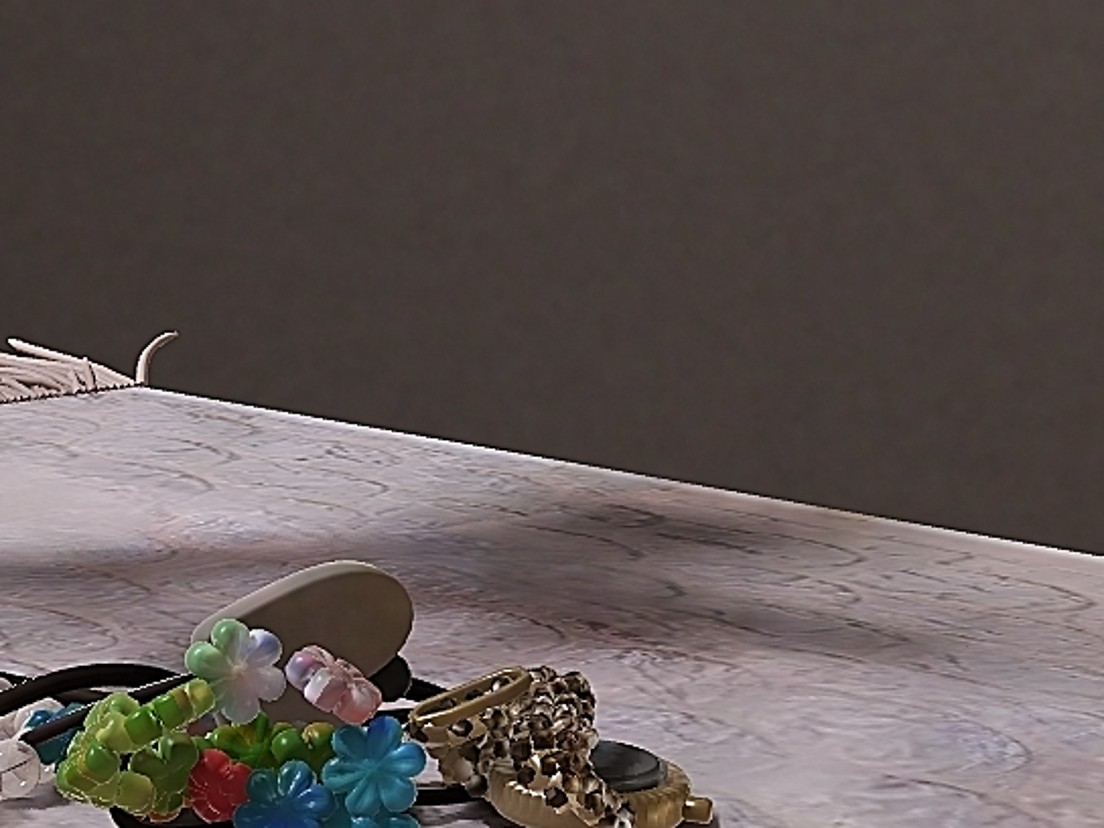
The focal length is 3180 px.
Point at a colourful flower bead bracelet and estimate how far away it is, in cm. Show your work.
Pixel: (201, 768)
Edge pixels: (109, 695), (417, 795)
Size in the image = √((417 - 109)² + (795 - 695)²) = 324 px
Physical size ≈ 4.1 cm
Distance = focal length · physical size / size in the image = 3180 · 4.1 / 324 = 40.2 cm
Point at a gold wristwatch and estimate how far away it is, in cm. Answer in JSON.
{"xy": [540, 709], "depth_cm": 41.7}
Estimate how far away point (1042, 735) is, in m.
0.468
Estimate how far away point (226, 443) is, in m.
0.708
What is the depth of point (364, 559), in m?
0.582
